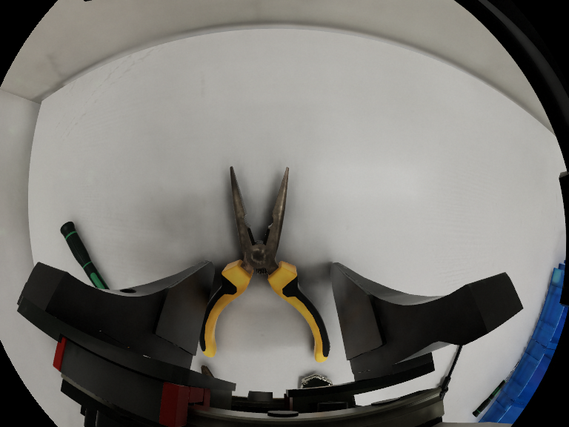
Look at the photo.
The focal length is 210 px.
The distance from the gripper fingertips to the spot at pixel (x=338, y=98) is what, in m? Looks like 0.127 m.
The spot at pixel (x=496, y=207): how far in front of the fingers, along the direction the hand points, in m? 0.030 m in the pointing direction.
Give the straight-line distance between the spot at pixel (x=484, y=81) and the tool tip. Give it in m. About 0.302 m.
